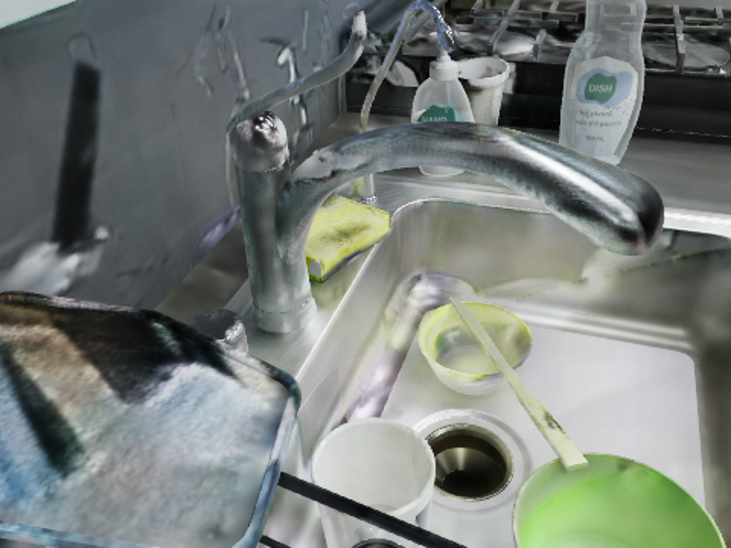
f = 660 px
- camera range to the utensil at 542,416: 53.7 cm
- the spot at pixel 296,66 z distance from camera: 80.3 cm
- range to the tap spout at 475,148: 38.2 cm
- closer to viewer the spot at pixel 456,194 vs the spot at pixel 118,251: The spot at pixel 118,251
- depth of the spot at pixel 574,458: 49.2 cm
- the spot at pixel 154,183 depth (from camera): 57.3 cm
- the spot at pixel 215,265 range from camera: 65.5 cm
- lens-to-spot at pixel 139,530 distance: 26.4 cm
